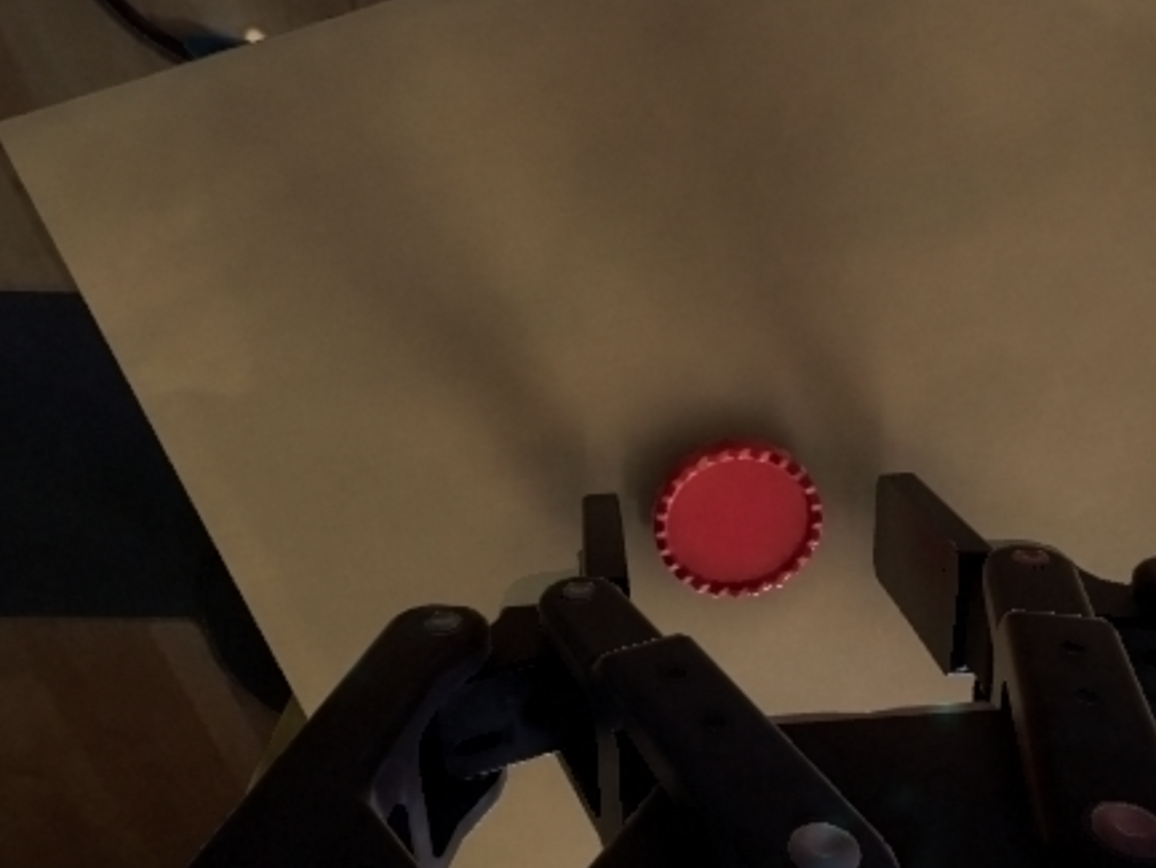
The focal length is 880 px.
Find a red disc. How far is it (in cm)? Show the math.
Pixel: (738, 546)
Edges: (651, 518), (821, 518)
Apparent span = 821 − 651 = 170 px
Real span ≈ 3.3 cm
Depth = focal length × real span / apparent span = 880 × 3.3 / 170 = 17.1 cm
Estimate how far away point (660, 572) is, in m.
0.179
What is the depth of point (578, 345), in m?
0.159
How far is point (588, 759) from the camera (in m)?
0.122
